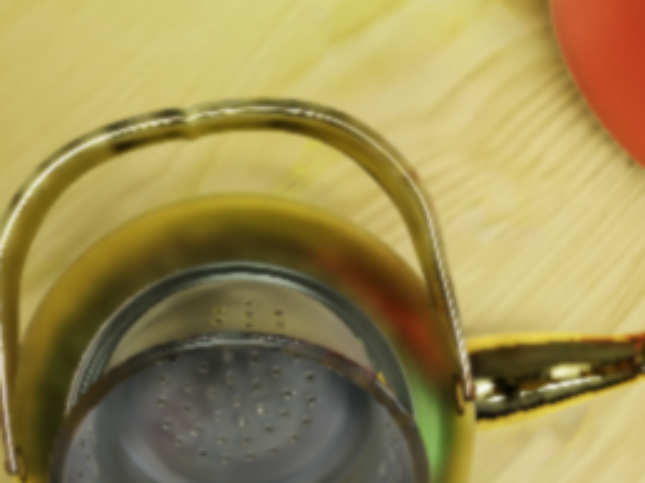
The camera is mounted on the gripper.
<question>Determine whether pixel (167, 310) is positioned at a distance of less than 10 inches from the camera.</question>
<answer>Yes.</answer>
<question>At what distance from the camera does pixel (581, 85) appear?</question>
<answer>10.5 inches.</answer>
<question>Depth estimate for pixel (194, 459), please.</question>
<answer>6.3 inches.</answer>
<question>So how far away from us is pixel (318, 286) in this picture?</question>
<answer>5.9 inches.</answer>
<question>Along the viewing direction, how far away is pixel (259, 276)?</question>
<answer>5.9 inches.</answer>
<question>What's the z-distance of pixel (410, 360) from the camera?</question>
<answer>5.9 inches.</answer>
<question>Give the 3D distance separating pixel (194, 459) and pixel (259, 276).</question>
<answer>2.0 inches.</answer>
